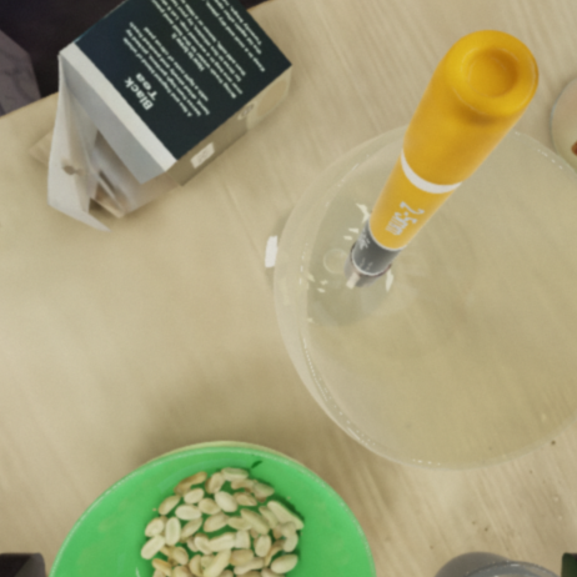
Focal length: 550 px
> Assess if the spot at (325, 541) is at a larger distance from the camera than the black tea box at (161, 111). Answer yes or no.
Yes.
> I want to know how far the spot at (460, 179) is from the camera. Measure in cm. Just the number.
10
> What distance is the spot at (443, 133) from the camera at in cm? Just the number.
9
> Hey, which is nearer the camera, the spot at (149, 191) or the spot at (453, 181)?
spot at (453, 181)
